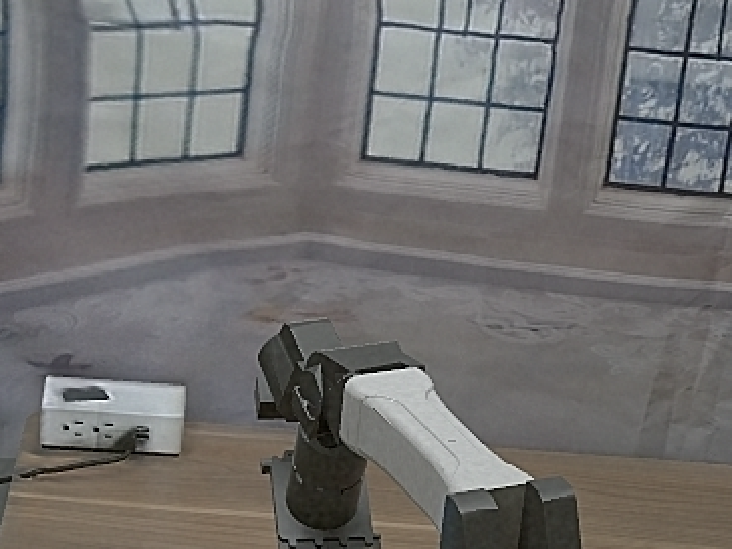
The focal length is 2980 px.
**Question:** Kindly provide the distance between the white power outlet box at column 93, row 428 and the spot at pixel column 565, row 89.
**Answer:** 0.57 m

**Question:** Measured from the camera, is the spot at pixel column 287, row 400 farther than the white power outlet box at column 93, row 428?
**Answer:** no

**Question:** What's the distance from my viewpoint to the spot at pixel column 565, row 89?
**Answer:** 2.83 m

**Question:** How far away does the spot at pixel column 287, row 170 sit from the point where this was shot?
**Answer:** 2.87 m

